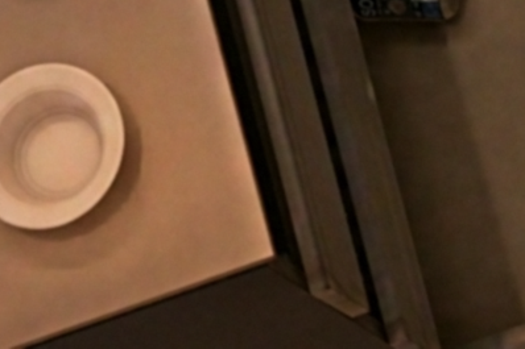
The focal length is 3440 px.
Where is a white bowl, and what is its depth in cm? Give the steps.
Pixel: (42, 115)
Edges: (44, 64), (44, 229)
Apparent span = 229 − 64 = 165 px
Physical span ≈ 15.4 cm
Distance from the camera = focal length × physical span ÷ apparent span = 3440 × 15.4 ÷ 165 = 321.1 cm
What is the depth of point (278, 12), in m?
3.352
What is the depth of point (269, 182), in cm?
330.5
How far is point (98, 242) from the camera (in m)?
3.118
